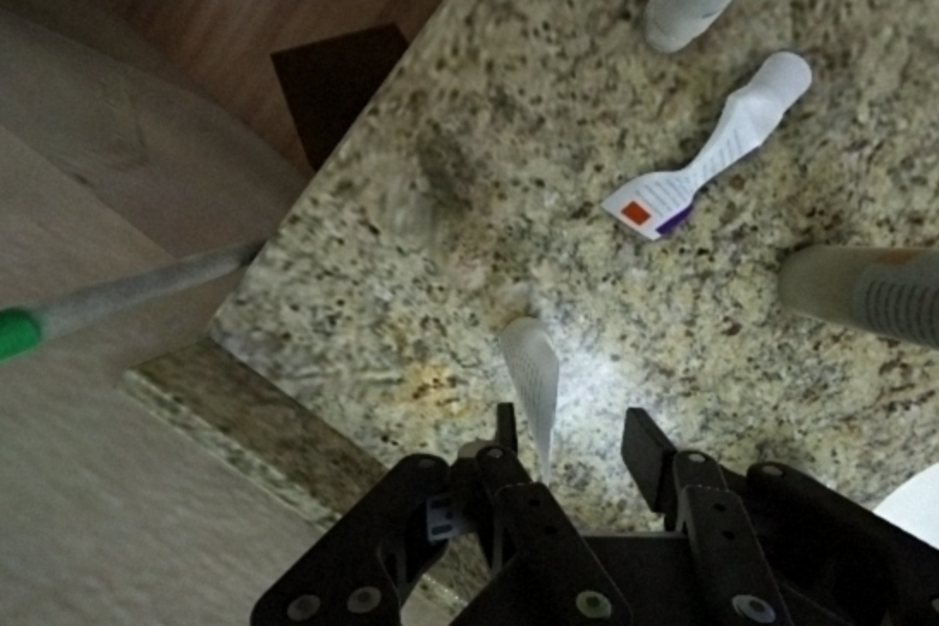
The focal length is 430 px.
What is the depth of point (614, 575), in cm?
8.3
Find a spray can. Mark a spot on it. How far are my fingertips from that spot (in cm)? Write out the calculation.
Where the fingertips would meet: at (567, 426), depth ≈ 17.1 cm
Spray can: at (822, 281), depth ≈ 27.6 cm
Ahead = object depth - fingertip depth = 27.6 - 17.1 = 10.5 cm
Right of the fingertips ≈ 18.2 cm
Down from the fingertips ≈ -7.5 cm
Straight-line distance = √(ahead² + right² + down²) = √(10.5² + 18.2² + (-7.5)²) = 22.3 cm
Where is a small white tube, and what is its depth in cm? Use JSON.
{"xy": [785, 83], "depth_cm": 25.6}
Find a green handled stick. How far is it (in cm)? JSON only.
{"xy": [49, 319], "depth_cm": 19.2}
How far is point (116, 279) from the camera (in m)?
0.229
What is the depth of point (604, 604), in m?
0.068
